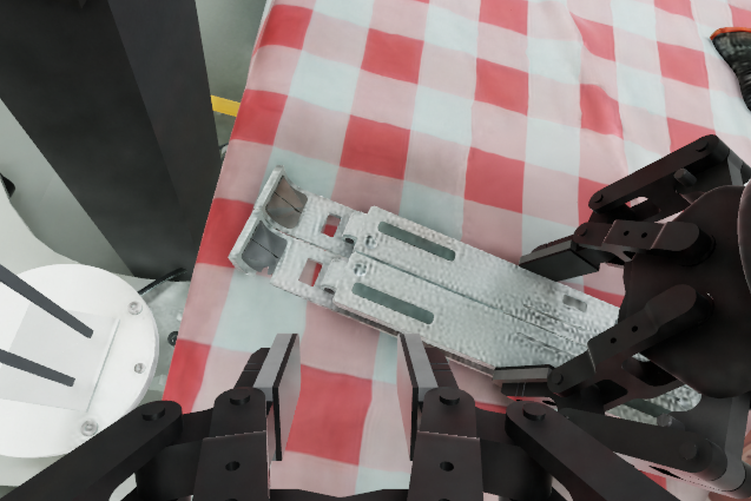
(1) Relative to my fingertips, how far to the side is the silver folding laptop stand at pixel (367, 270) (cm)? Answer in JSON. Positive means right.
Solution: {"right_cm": 0.8}
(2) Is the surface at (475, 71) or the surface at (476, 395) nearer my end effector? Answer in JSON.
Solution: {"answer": "surface at (476, 395)"}
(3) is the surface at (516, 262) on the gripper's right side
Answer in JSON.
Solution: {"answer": true}
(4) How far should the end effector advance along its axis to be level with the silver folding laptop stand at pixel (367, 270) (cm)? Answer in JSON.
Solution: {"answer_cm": 9.7}
